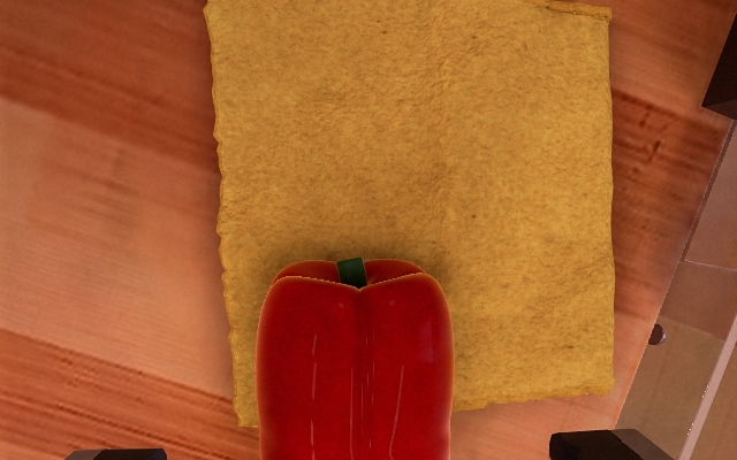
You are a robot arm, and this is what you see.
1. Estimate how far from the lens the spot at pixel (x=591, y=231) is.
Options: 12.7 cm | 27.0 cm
12.7 cm
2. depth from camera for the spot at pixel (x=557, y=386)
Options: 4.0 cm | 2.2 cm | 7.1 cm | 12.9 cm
12.9 cm
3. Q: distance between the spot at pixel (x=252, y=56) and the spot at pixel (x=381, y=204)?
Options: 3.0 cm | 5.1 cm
5.1 cm
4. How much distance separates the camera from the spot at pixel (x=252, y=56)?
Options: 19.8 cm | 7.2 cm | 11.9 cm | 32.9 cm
11.9 cm
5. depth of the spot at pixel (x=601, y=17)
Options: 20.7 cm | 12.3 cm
12.3 cm
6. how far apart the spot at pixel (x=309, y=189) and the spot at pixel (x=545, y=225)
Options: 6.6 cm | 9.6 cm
6.6 cm
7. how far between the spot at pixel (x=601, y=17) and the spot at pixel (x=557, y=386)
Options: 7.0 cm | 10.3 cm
10.3 cm
